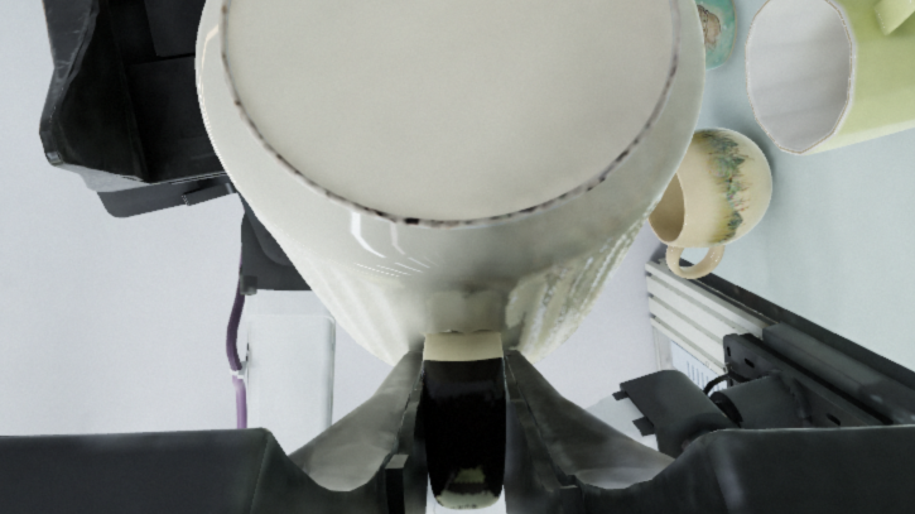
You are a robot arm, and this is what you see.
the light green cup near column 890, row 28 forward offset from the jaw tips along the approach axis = 17.4 cm
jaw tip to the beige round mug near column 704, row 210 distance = 41.5 cm
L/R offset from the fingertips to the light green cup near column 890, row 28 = right: 18.8 cm
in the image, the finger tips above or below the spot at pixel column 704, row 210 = below
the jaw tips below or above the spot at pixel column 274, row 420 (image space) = above
